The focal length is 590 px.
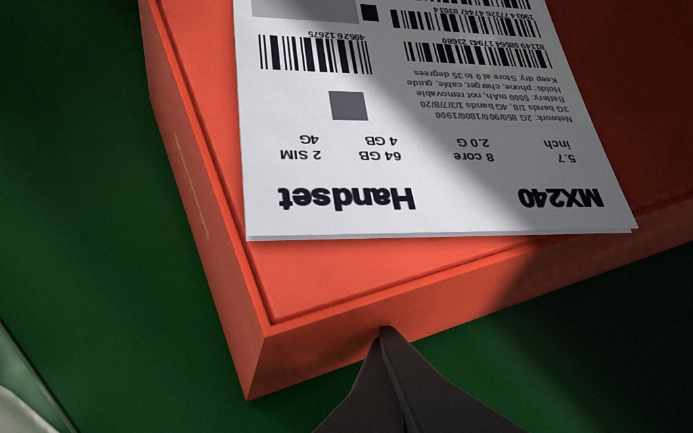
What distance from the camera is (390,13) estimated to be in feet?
0.44

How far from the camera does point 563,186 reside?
118mm

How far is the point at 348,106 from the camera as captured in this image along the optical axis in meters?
0.12

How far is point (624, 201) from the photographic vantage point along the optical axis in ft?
0.39

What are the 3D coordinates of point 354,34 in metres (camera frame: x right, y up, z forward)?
(0.002, 0.039, 0.127)

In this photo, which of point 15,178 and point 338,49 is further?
point 15,178

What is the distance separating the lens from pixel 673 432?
157 millimetres

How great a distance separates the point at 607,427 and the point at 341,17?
122 mm

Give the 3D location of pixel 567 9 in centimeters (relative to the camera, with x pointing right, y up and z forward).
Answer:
(5.7, 5.3, 15.2)

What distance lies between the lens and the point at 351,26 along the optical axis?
0.421 ft

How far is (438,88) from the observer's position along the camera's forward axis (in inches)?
4.92

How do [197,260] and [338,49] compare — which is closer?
[338,49]

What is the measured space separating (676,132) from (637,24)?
3.5cm

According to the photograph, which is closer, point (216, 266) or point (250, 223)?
point (250, 223)

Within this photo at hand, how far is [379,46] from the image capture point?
0.13m

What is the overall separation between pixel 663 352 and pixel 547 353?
0.04 meters

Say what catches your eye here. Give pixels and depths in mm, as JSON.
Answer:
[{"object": "red box", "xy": [555, 264], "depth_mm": 136}]

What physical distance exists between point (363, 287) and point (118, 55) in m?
0.12
